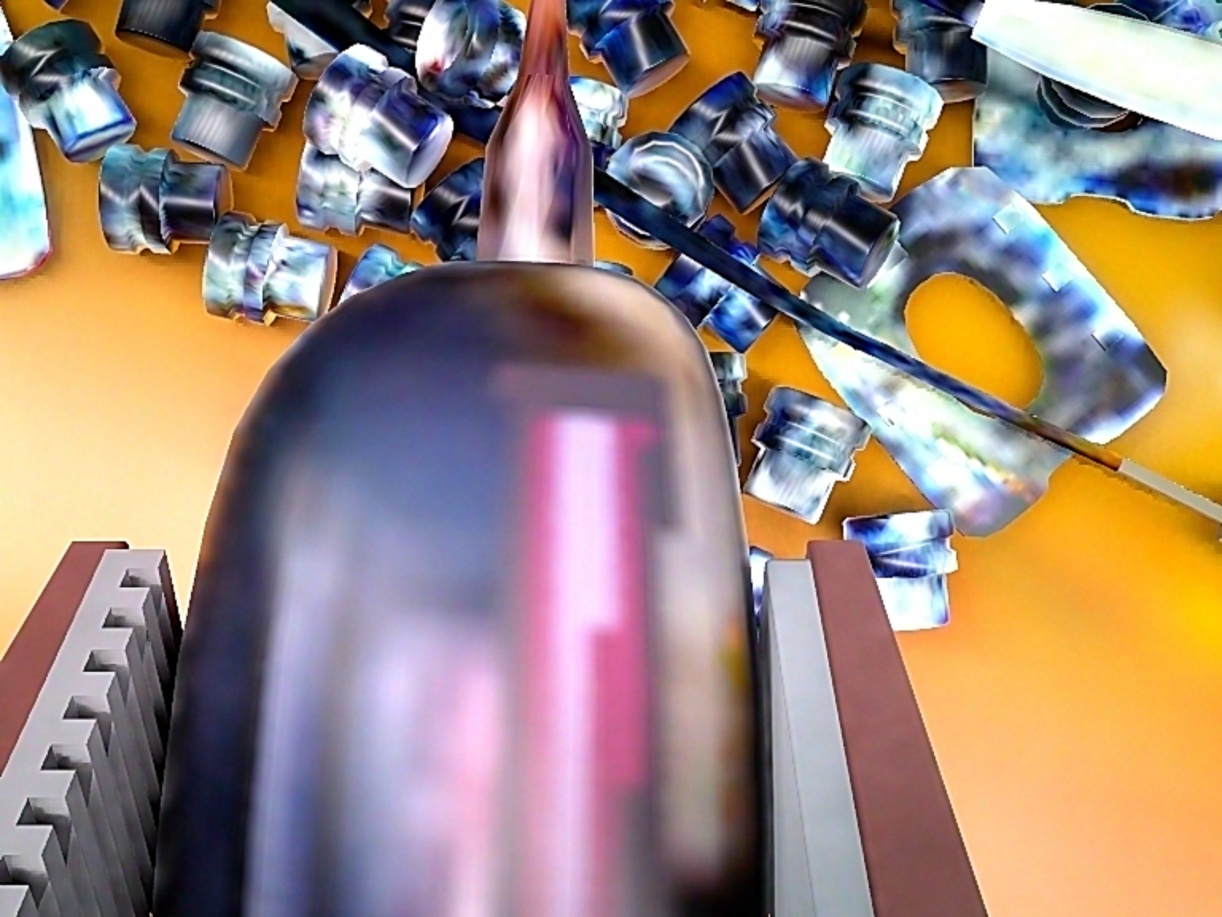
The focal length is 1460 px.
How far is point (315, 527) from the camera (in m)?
0.091
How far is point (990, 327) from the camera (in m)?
0.234
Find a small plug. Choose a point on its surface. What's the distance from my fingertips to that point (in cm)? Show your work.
Where the fingertips would meet: pixel (473, 652), depth ≈ 10.5 cm
Small plug: pixel (225, 70), depth ≈ 22.2 cm
Ahead = object depth - fingertip depth = 22.2 - 10.5 = 11.7 cm
Right of the fingertips ≈ -4.9 cm
Down from the fingertips ≈ -7.3 cm
Distance = √(ahead² + right² + down²) = √(11.7² + (-4.9)² + (-7.3)²) = 14.6 cm
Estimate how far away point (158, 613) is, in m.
0.098
